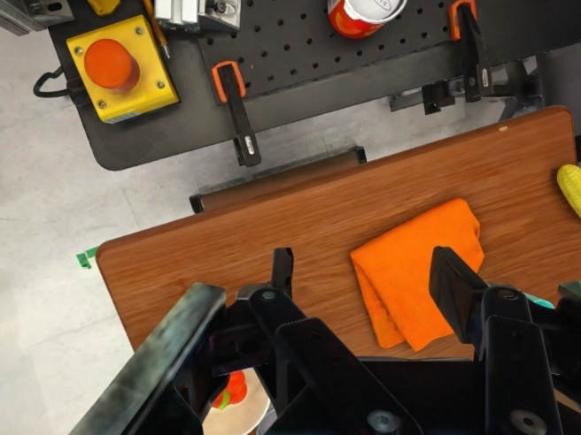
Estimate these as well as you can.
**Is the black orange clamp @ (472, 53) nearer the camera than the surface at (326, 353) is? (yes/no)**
no

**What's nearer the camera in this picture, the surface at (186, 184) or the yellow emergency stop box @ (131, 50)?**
the yellow emergency stop box @ (131, 50)

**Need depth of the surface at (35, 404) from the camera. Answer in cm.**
123.0 centimeters

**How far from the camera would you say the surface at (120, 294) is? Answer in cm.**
45.0 centimeters

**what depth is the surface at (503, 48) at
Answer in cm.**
47.4 centimeters

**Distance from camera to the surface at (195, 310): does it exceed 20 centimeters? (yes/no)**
no

